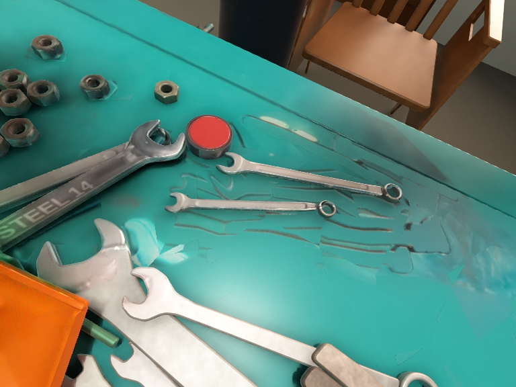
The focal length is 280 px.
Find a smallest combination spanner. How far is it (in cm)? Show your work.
Position in the image: (200, 203)
Edges: (176, 202), (335, 208)
Span in pixels = √((335 − 176)² + (208 − 202)²) = 159 px
Real span ≈ 10.8 cm
Depth = focal length × real span / span in pixels = 280 × 10.8 / 159 = 19.0 cm
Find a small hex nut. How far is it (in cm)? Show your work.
Position in the image: (162, 99)
Edges: (154, 92), (179, 92)
Span in pixels = 179 − 154 = 25 px
Real span ≈ 1.9 cm
Depth = focal length × real span / span in pixels = 280 × 1.9 / 25 = 21.3 cm
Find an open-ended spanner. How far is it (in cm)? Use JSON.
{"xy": [155, 285], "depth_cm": 14.7}
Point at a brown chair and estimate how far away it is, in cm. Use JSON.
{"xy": [416, 80], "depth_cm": 100.6}
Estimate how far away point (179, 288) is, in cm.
15.9
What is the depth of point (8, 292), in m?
0.115
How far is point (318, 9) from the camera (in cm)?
103.3
